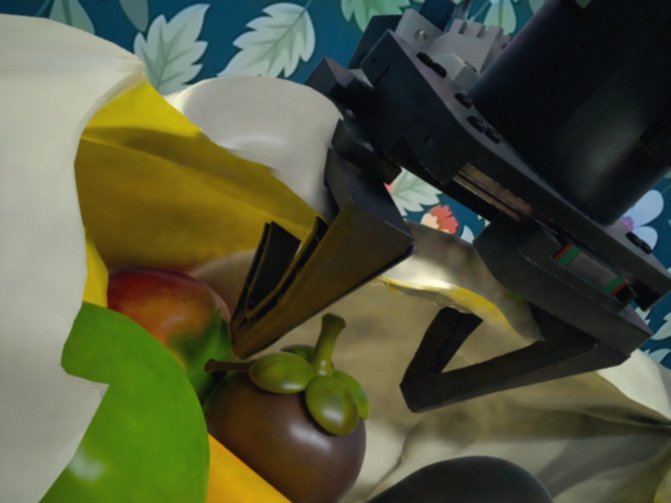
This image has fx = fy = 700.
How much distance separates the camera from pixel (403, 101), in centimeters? Approximately 18.3 cm
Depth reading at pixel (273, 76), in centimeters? Approximately 48.0 cm
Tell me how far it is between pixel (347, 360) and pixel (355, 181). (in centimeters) Approximately 15.5 cm
